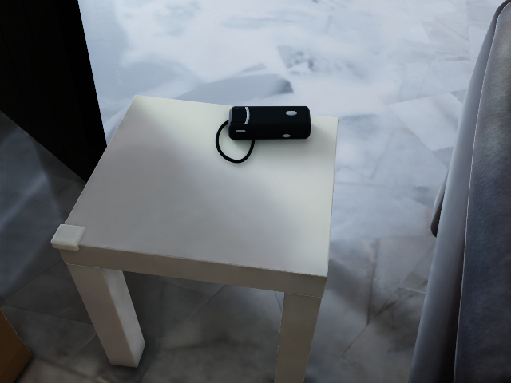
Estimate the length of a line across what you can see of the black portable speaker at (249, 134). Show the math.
True size ~ 14.3 cm
Edge pixels: (216, 134), (310, 134)
Apparent size = 310 - 216 = 94 px
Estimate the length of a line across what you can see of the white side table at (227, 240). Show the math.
True size ~ 34.0 cm
Edge pixels: (64, 223), (328, 252)
Apparent size = sqrt((328 - 64)**2 + (252 - 223)**2) = 266 px
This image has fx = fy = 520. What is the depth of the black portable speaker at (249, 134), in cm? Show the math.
Depth = focal length * true size / apparent size = 520 * 14.3 / 94 = 79.1 cm
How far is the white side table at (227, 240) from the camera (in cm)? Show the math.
Depth = focal length * true size / apparent size = 520 * 34.0 / 266 = 66.5 cm
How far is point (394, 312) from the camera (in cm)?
99.7
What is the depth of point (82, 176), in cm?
120.3
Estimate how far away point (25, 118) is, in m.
1.271
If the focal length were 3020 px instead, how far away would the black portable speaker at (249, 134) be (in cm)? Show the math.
Depth = focal length * true size / apparent size = 3020 * 14.3 / 94 = 459.4 cm
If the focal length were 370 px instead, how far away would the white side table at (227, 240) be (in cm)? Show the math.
Depth = focal length * true size / apparent size = 370 * 34.0 / 266 = 47.3 cm
